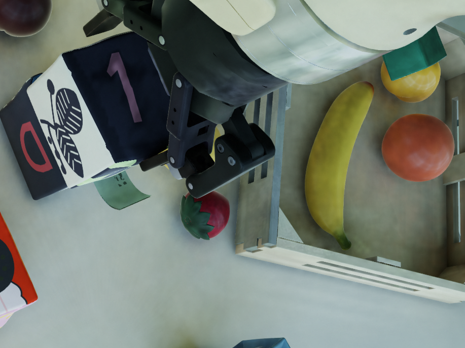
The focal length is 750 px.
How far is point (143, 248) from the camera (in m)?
0.64
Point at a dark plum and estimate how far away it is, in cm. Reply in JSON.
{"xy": [26, 1], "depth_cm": 57.9}
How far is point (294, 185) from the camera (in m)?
0.73
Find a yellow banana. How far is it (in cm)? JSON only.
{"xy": [348, 112], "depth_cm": 74.6}
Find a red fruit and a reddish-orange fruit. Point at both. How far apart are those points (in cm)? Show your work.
Red fruit: at (199, 223), depth ≈ 63.4 cm
Reddish-orange fruit: at (427, 144), depth ≈ 75.4 cm
Gap in the image plane ≈ 23.9 cm
Depth gap = 75.4 - 63.4 = 12.0 cm
Total distance = √(gap in the image plane² + depth gap²) = √(23.9² + 12.0²) = 26.7 cm
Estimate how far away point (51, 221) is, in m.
0.60
